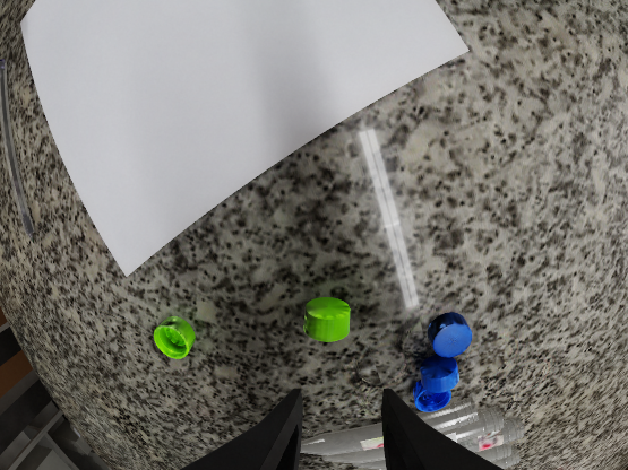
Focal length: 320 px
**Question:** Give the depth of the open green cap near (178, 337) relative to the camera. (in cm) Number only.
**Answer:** 16.5

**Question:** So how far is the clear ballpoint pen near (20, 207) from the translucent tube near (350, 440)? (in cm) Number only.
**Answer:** 26.2

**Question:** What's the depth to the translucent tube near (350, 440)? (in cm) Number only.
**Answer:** 16.2

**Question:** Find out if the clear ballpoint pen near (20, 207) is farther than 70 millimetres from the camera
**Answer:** Yes

